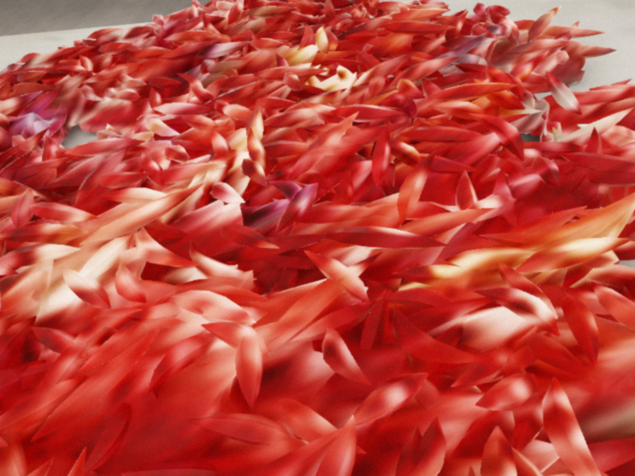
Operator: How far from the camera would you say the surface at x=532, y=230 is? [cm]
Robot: 8.4 centimetres
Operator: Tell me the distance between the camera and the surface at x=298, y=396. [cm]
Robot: 7.2 centimetres
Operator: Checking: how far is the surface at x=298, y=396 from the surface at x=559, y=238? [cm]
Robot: 5.8 centimetres
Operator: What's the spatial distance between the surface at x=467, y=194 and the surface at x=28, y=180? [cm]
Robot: 12.5 centimetres
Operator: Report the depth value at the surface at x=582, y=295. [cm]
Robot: 7.6 centimetres
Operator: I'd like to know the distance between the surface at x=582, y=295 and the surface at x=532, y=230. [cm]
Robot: 1.6 centimetres
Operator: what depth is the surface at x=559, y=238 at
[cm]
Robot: 7.8 centimetres
